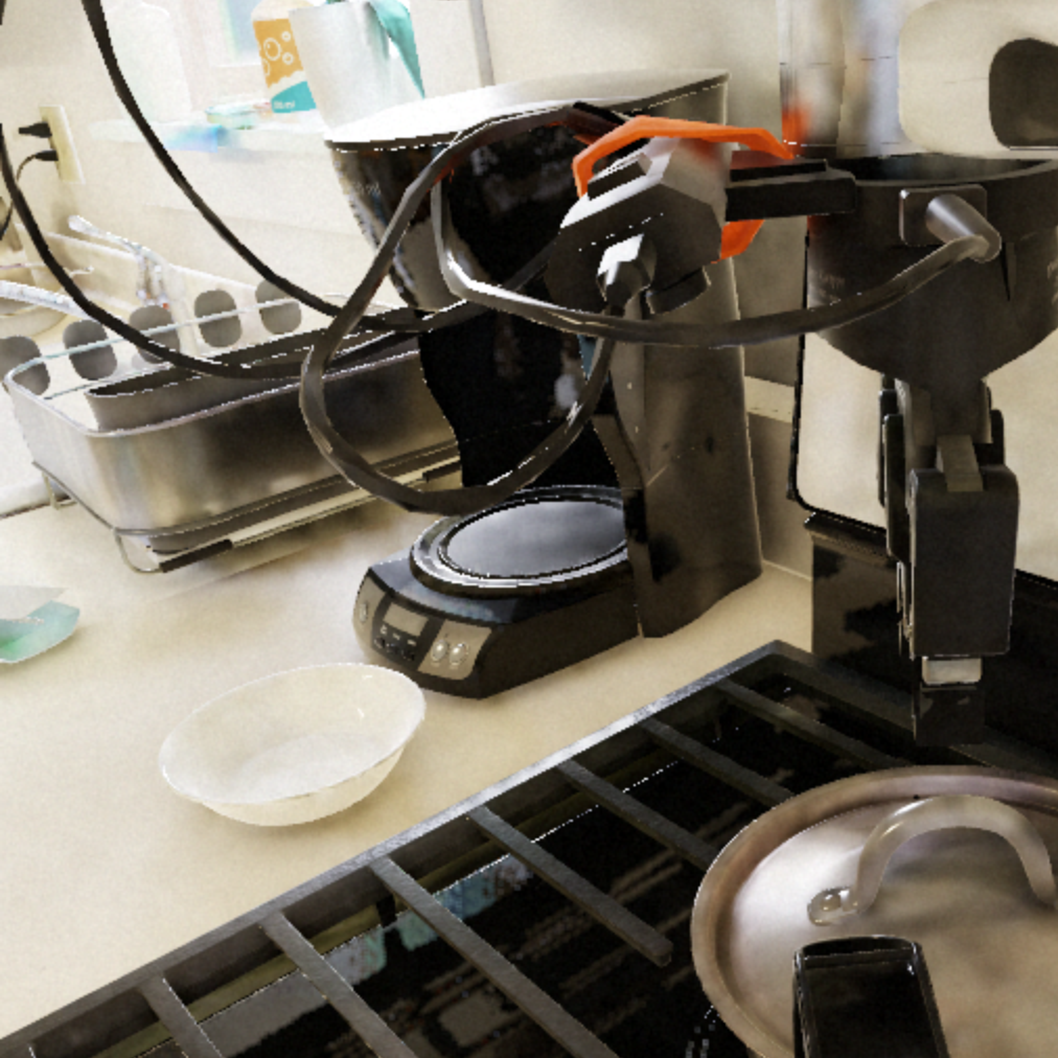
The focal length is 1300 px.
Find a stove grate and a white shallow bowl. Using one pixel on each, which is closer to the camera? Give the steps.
Stove grate: at (849, 691), depth ≈ 65.6 cm
White shallow bowl: at (335, 716), depth ≈ 73.3 cm
Depths: 65.6 < 73.3
Closer: stove grate
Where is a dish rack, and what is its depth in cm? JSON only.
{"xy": [228, 448], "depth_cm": 89.8}
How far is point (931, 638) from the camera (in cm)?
36.6
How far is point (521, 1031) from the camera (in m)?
0.534
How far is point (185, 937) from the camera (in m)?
0.586
